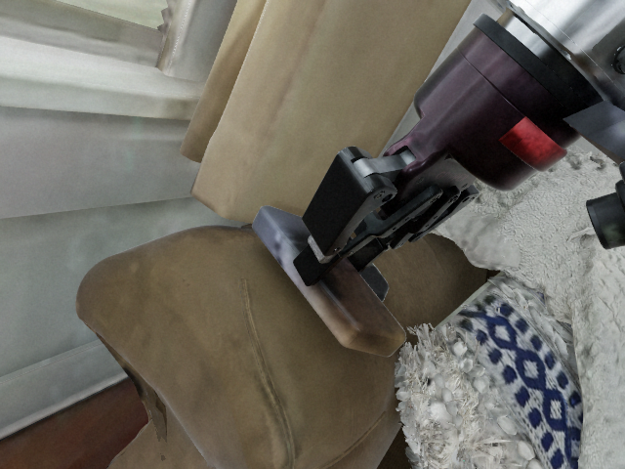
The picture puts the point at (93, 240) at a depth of 59 centimeters.
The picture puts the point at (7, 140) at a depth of 32 centimeters.
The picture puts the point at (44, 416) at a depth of 77 centimeters.
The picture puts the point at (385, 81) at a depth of 30 centimeters.
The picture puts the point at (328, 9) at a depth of 25 centimeters.
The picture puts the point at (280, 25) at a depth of 26 centimeters.
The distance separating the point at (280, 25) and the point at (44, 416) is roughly 89 centimeters.
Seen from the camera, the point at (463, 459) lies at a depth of 35 centimeters.
